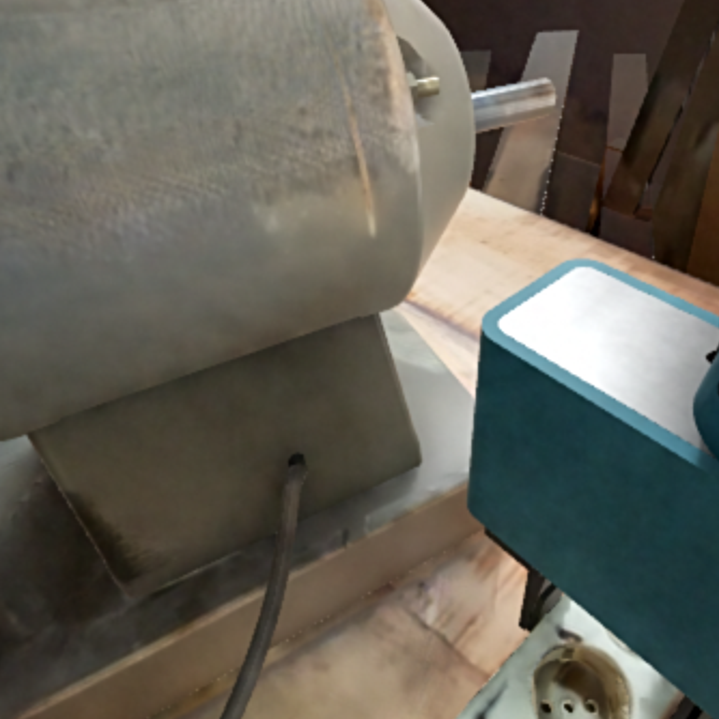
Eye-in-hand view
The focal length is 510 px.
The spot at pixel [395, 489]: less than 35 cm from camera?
yep
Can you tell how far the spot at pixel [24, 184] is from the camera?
12.3 cm
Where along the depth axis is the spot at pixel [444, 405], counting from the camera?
26.9 cm
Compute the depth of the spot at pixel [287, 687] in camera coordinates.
23.0 cm
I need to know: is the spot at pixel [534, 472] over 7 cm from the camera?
yep
